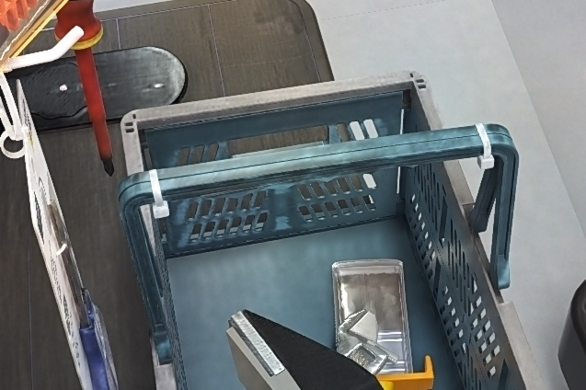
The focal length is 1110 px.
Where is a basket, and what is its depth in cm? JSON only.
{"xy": [291, 276], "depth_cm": 79.6}
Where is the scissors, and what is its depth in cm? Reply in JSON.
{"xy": [87, 360], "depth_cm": 51.0}
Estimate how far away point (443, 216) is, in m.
0.711
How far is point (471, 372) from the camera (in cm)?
70.7
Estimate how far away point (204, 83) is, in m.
0.918
